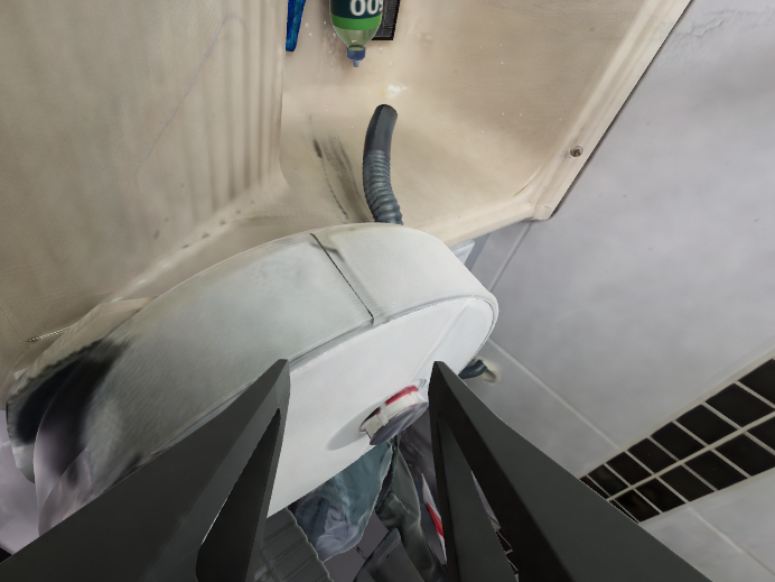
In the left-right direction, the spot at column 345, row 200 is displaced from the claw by 2 cm left.
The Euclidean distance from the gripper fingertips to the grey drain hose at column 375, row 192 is 21 cm.
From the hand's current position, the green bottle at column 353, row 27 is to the left.
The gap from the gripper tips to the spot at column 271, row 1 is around 25 cm.
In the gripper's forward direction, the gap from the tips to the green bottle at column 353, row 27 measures 42 cm.
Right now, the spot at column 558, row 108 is 45 cm from the gripper tips.
